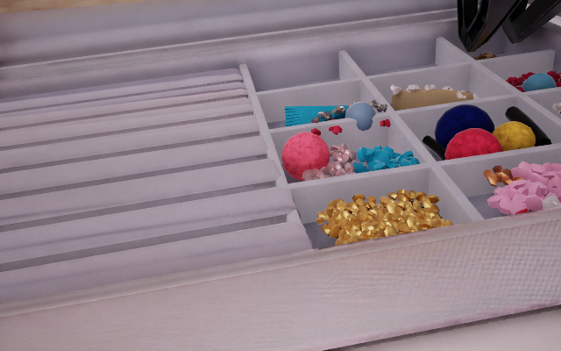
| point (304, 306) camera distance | 15 cm |
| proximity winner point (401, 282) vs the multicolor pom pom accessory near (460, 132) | Point (401, 282) |
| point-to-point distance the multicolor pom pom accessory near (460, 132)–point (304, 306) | 10 cm |
